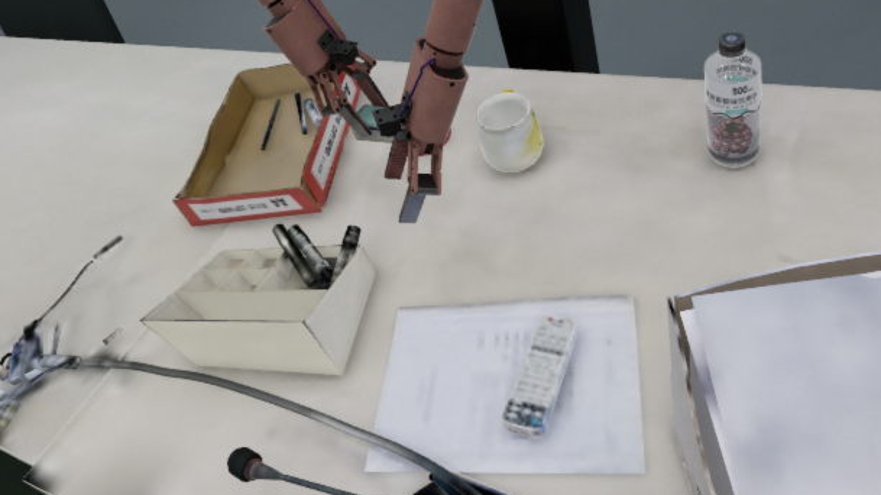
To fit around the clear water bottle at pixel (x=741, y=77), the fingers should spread 6.5 cm.
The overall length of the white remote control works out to 14.3 cm.
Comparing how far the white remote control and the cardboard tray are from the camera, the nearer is the white remote control.
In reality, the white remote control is 4.8 cm wide.
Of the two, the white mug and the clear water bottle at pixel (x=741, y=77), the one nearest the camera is the clear water bottle.
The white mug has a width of 9.0 cm.
